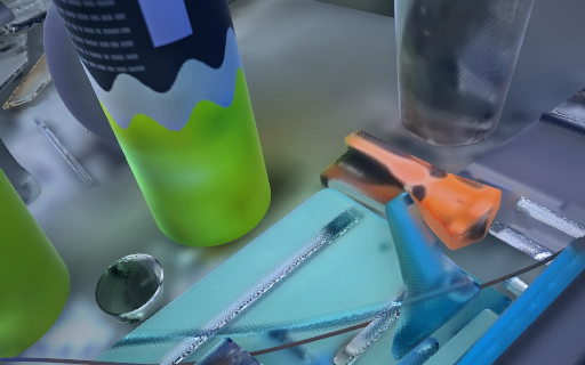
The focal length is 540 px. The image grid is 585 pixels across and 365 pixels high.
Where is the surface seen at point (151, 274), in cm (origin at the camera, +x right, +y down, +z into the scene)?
(-6.5, 4.3, 25.1)

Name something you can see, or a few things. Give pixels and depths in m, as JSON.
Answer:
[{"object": "small cup", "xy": [118, 286], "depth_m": 0.249}, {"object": "green spray can", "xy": [190, 74], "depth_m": 0.197}]

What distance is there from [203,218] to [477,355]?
0.439 ft

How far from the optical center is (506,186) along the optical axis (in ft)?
0.87

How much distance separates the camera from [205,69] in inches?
7.86

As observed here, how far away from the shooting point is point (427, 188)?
252 millimetres

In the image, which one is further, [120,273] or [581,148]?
[581,148]

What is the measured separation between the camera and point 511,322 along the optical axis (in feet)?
0.53

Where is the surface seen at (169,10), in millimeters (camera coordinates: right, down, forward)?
(-41, -57, 179)

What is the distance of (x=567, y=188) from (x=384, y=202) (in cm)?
8.8

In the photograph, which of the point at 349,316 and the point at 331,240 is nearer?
the point at 349,316

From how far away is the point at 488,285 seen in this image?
21.5 cm

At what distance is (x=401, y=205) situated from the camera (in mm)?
244

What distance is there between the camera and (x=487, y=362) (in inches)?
6.10

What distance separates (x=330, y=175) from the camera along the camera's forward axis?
276mm

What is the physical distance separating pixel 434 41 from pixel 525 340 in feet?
0.49

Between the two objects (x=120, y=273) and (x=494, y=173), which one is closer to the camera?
(x=120, y=273)

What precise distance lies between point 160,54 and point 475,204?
15.0cm
